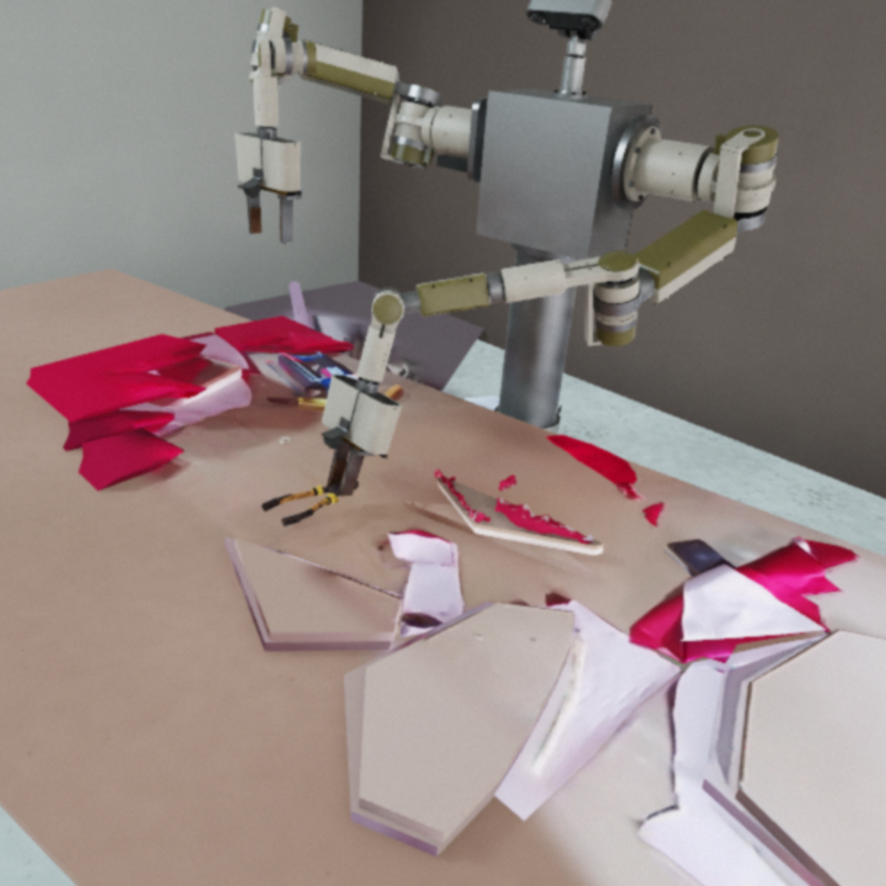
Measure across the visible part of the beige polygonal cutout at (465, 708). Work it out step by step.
Physical size ≈ 22.0 cm
Edge pixels: (365, 667), (528, 735)
Apparent size = √((528 - 365)² + (735 - 667)²) = 177 px
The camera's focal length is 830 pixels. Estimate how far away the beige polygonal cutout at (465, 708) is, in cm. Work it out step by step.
Distance from the camera = focal length × physical size / apparent size = 830 × 22.0 / 177 = 103.2 cm
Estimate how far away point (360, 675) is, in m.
1.059
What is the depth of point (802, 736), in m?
0.990
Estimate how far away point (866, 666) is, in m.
1.107
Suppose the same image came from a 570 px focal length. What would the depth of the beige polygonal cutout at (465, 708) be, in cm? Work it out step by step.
Distance from the camera = focal length × physical size / apparent size = 570 × 22.0 / 177 = 70.8 cm
